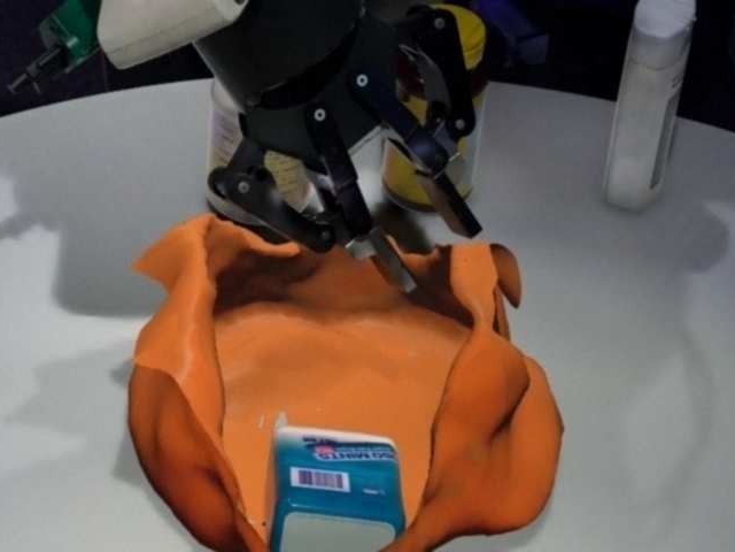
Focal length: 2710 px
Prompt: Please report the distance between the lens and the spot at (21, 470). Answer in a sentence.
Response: I'd say 127 centimetres.

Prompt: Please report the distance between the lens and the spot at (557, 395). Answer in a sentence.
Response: I'd say 134 centimetres.

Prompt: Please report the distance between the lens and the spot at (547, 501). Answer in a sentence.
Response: I'd say 129 centimetres.

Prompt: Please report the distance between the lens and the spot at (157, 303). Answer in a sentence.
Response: I'd say 137 centimetres.

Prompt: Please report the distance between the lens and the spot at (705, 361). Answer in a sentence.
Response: I'd say 137 centimetres.

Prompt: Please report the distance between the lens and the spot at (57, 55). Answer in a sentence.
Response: I'd say 125 centimetres.

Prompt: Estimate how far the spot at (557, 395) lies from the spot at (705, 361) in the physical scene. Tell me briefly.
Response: About 8 centimetres.

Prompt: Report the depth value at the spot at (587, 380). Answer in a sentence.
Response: It's about 135 centimetres away.

